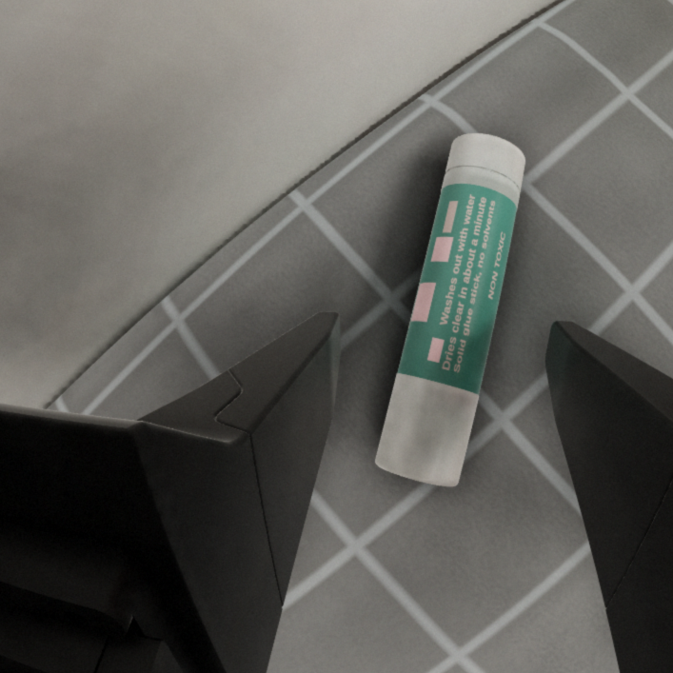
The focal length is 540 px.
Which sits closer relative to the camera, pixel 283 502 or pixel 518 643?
pixel 283 502

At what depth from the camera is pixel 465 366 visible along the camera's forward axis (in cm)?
11.1

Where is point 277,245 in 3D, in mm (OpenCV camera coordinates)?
(-16, -24, 143)

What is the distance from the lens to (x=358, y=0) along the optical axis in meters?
0.10

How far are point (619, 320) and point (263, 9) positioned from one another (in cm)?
11.0

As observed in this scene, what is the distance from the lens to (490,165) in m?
0.12

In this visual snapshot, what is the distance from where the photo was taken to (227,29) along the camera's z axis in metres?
0.09

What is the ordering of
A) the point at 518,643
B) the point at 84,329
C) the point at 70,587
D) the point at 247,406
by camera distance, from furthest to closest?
the point at 84,329
the point at 518,643
the point at 247,406
the point at 70,587

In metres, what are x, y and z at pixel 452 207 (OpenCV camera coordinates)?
(0.026, -0.029, 0.118)

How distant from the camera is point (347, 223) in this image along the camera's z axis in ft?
0.46

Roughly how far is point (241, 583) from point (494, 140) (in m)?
0.11

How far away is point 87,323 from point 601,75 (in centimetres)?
16.5

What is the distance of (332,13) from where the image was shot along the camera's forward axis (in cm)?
10.4

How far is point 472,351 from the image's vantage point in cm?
11.2

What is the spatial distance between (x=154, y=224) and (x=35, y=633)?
0.10m

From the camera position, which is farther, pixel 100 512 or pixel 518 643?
pixel 518 643

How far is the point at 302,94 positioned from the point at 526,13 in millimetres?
88

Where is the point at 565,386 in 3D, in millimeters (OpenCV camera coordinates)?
(42, 10, 93)

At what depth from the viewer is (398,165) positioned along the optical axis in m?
0.14

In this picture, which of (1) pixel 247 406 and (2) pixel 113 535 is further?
(1) pixel 247 406

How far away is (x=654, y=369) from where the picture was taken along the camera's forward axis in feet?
0.25

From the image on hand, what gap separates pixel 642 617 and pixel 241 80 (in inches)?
4.86

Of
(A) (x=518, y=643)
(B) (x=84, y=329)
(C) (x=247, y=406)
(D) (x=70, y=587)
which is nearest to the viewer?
(D) (x=70, y=587)
